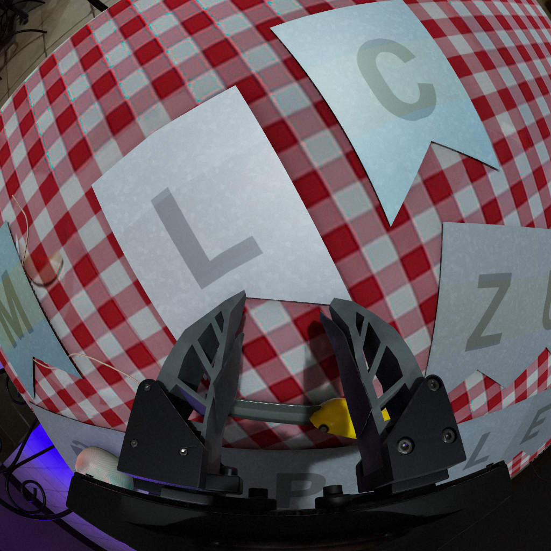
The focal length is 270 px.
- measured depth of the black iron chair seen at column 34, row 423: 34.4 centimeters
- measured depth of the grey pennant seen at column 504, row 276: 16.3 centimeters
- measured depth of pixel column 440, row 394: 7.1 centimeters
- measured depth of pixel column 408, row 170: 14.9 centimeters
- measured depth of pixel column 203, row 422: 7.3 centimeters
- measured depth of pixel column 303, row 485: 20.1 centimeters
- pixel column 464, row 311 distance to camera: 16.9 centimeters
